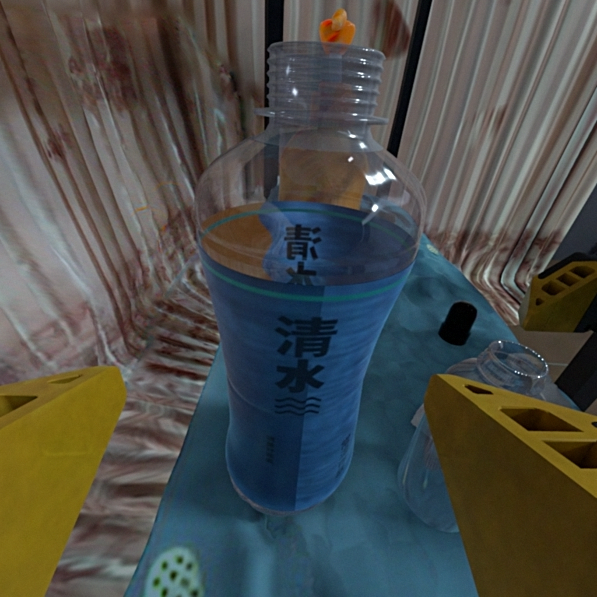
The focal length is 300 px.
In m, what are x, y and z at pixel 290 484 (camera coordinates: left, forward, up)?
(0.004, 0.163, -0.100)

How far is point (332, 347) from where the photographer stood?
11.1cm

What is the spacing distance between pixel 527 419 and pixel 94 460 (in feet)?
0.368

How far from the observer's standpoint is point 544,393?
23.6 centimetres

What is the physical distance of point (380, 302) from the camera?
0.106 meters

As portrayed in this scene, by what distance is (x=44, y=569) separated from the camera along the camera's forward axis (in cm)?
6.8

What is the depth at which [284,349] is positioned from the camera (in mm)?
110

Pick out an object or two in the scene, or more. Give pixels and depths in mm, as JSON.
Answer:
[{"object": "small black bottle cap", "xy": [449, 327], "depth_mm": 344}, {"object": "large blue-labeled plastic bottle", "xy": [286, 225], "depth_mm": 83}]

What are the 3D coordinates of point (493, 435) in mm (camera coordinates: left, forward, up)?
(-42, 65, -29)

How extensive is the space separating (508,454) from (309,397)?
0.258 feet

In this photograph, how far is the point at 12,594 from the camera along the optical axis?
6.0 cm

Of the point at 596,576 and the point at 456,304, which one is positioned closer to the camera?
the point at 596,576

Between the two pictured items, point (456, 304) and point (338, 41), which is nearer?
point (338, 41)

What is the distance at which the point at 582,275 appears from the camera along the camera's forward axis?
21.5cm

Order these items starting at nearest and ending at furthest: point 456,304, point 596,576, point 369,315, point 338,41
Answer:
point 596,576
point 369,315
point 338,41
point 456,304

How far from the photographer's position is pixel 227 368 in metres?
0.143

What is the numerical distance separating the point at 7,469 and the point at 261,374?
77 mm
